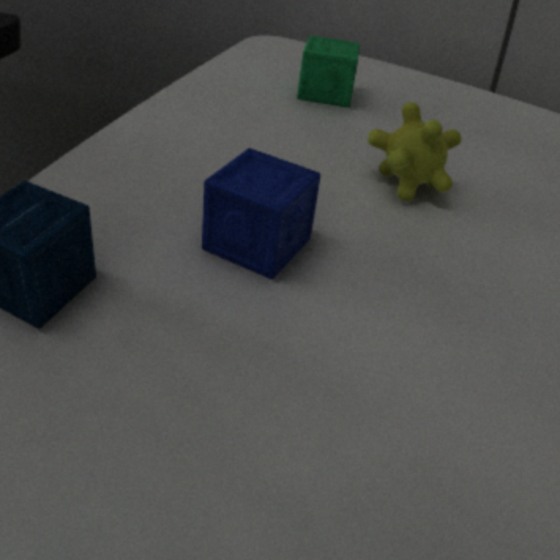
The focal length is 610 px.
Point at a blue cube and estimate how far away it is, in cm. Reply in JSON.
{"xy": [270, 216], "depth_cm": 35.4}
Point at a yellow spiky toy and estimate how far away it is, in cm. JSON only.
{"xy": [415, 163], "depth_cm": 45.1}
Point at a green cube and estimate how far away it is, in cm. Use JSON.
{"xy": [338, 68], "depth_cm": 57.6}
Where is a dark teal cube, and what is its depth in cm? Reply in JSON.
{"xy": [38, 224], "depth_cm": 30.9}
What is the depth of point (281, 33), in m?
0.76
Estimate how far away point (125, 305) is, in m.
0.35
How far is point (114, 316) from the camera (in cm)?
33.8
